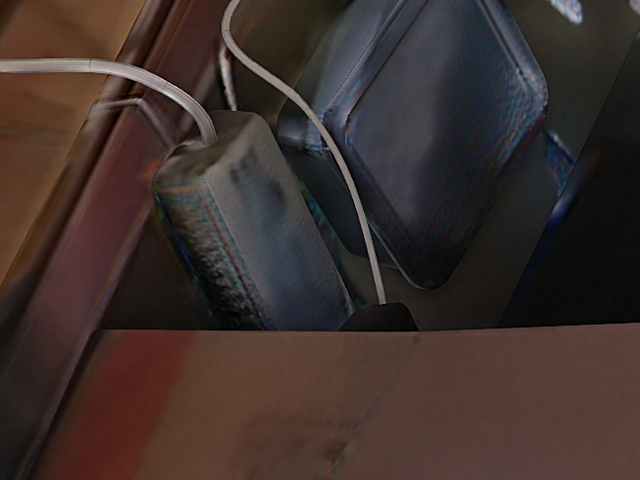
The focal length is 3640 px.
Operator: distance from camera to pixel (270, 468) in cm? No need to be exact.
Robot: 139
Operator: Pixel (230, 132) and pixel (514, 462): which is further from the camera?
Robot: pixel (230, 132)
Operator: If you stretched a string from pixel (270, 468) straight to pixel (514, 462), how long would it be in cm? No need to be exact.
Robot: 12
Operator: For the log: distance between pixel (230, 132) and pixel (157, 331) in cm? No need to be exact.
Robot: 10
Operator: Estimate depth: pixel (331, 369). I need it in cm. No need to be exact.
Robot: 140
Operator: From this vantage point, how far off is pixel (371, 195) in cm? No need to be exact.
Robot: 157
Operator: How far into the scene is pixel (157, 331), counting from the camera in cm? No need to be exact.
Robot: 148
